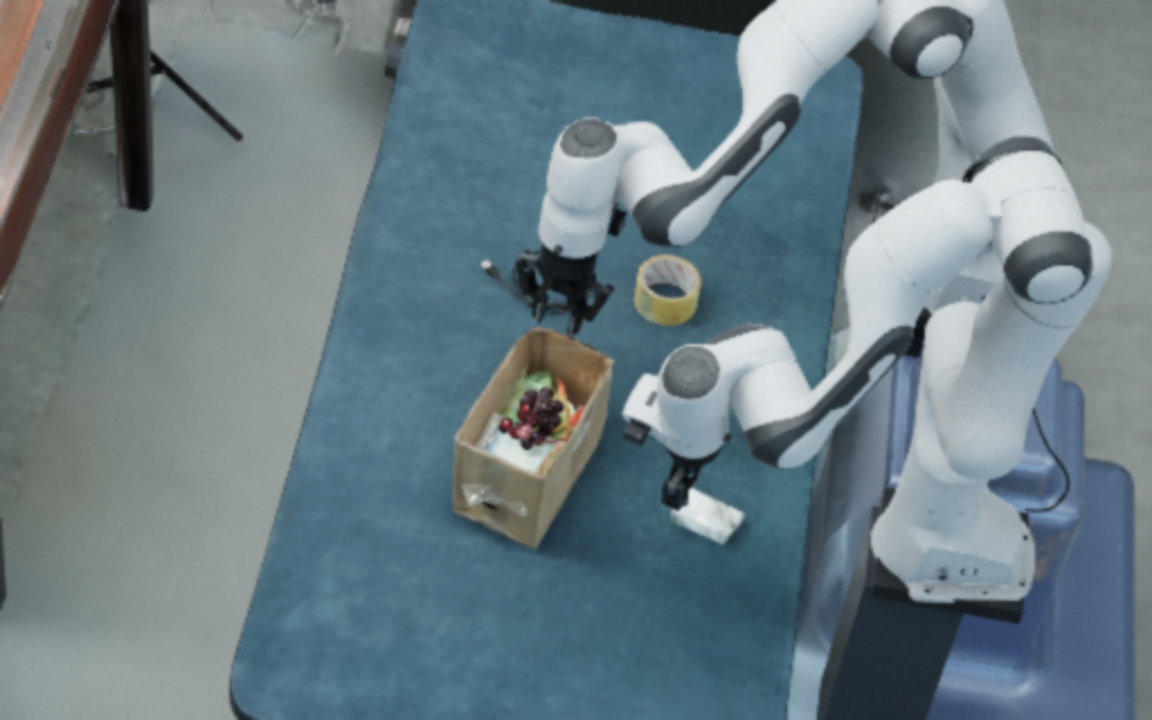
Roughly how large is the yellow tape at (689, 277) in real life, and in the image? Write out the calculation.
True size ≈ 10.4 cm
Opposite edges: (660, 323), (674, 256)
Apparent size = √((674 − 660)² + (323 − 256)²) = 68 px
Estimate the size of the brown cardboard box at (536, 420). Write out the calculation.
True size ≈ 28.1 cm
Opposite edges: (478, 521), (582, 344)
Apparent size = √((582 − 478)² + (521 − 344)²) = 205 px
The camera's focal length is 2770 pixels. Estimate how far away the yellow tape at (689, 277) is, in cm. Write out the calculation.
Distance = focal length × true size / apparent size = 2770 × 10.4 / 68 = 423.6 cm
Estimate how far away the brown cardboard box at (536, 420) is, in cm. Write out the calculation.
Distance = focal length × true size / apparent size = 2770 × 28.1 / 205 = 379.7 cm
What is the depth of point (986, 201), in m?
3.23
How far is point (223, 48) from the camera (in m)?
5.37
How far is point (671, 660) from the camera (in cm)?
363.4
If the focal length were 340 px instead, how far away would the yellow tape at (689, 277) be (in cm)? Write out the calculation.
Distance = focal length × true size / apparent size = 340 × 10.4 / 68 = 52.0 cm
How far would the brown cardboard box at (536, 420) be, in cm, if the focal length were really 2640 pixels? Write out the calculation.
Distance = focal length × true size / apparent size = 2640 × 28.1 / 205 = 361.9 cm
